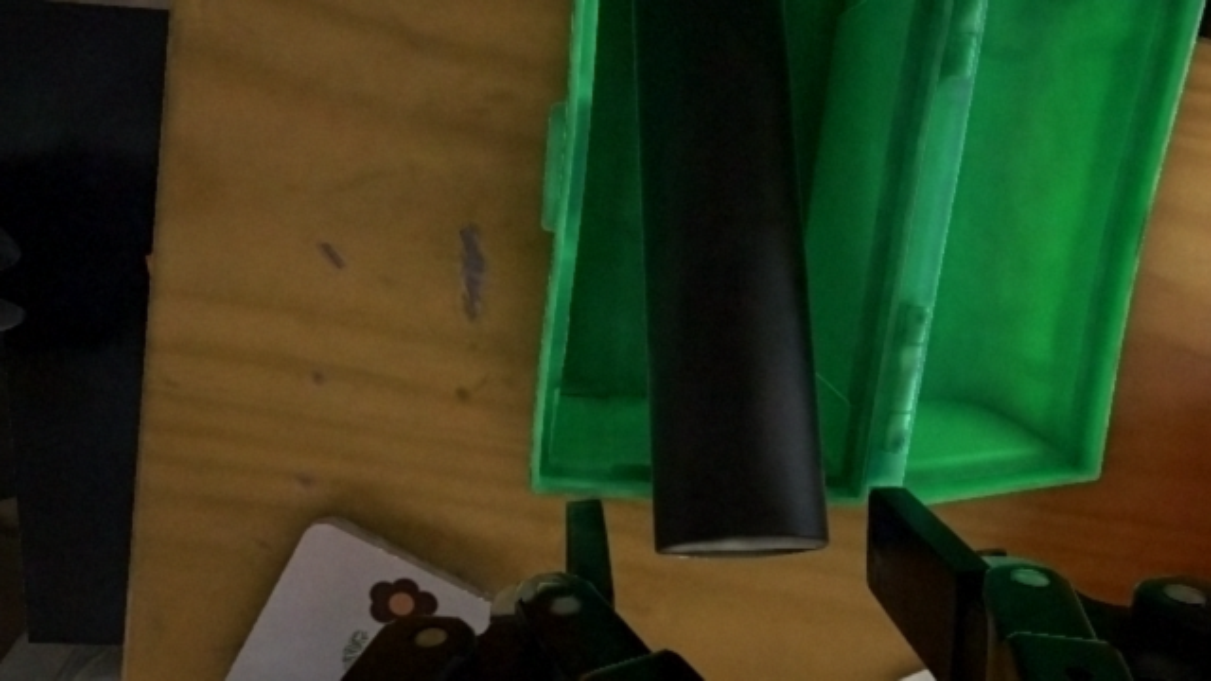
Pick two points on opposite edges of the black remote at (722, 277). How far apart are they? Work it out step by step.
Physical size ≈ 3.7 cm
Opposite edges: (643, 281), (807, 274)
Size in the image = sqrt((807 - 643)^2 + (281 - 274)^2) = 164 px
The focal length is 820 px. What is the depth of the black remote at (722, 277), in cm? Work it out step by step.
Depth = focal length * physical size / size in the image = 820 * 3.7 / 164 = 18.5 cm
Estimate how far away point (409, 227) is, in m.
0.228
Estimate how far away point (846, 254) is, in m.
0.198
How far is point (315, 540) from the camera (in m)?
0.229
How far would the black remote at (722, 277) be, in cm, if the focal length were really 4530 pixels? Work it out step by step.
Depth = focal length * physical size / size in the image = 4530 * 3.7 / 164 = 102.2 cm
